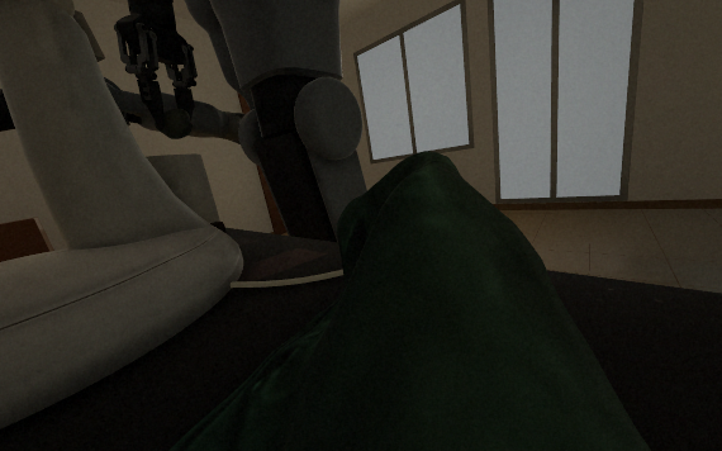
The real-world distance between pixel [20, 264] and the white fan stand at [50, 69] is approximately 0.126 meters.
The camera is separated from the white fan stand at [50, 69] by 0.171 meters.
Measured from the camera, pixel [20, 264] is 0.163 meters away.
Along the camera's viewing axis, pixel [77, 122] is 0.181 meters out.
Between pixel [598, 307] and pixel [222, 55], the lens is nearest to pixel [598, 307].
